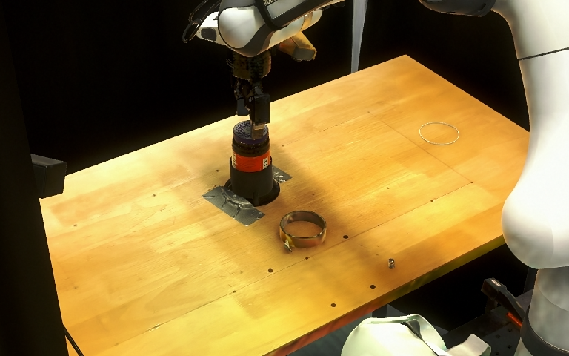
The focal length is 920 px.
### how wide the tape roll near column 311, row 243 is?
~0.08 metres

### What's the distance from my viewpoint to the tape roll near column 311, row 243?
~1.61 metres

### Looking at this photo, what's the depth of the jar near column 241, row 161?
~1.67 metres

